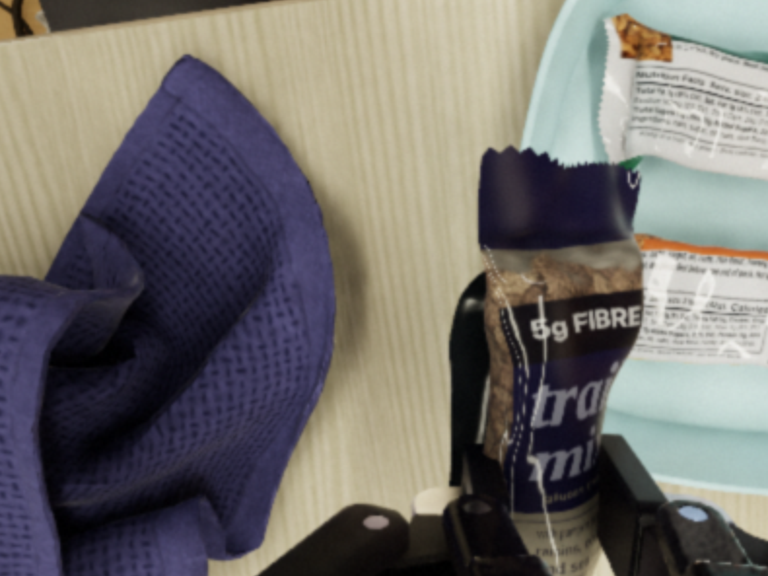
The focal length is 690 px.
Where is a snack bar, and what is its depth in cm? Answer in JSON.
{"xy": [562, 325], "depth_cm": 13.8}
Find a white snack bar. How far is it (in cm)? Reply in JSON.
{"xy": [702, 108], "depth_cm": 20.4}
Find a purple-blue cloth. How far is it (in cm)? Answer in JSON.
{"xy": [152, 423], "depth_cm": 23.0}
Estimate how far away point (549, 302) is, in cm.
13.6
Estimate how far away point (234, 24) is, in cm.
22.8
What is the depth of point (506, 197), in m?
0.13
